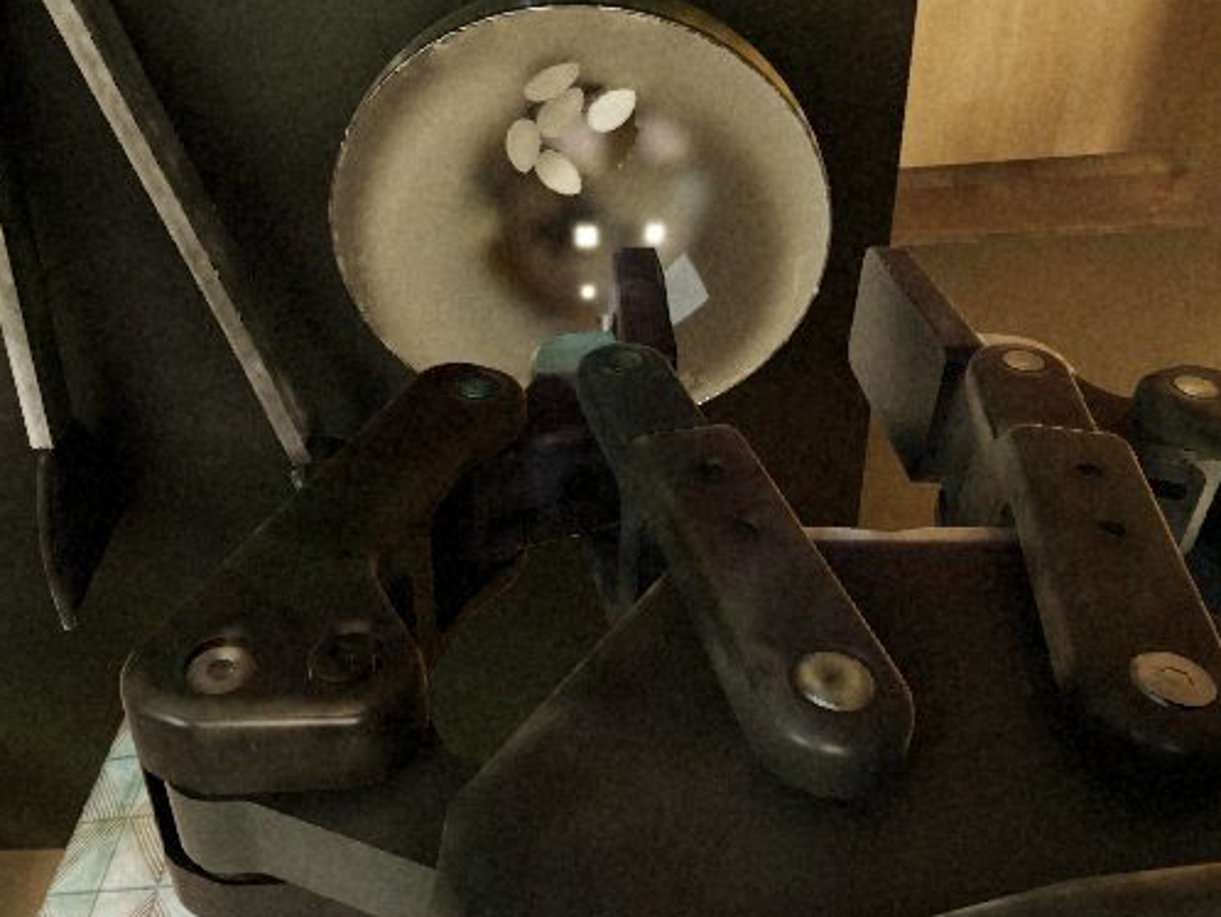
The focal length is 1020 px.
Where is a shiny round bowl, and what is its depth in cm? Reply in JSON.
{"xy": [489, 231], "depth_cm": 30.3}
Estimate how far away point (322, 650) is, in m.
0.081
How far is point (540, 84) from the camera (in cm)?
27.8
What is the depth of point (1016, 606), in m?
0.092
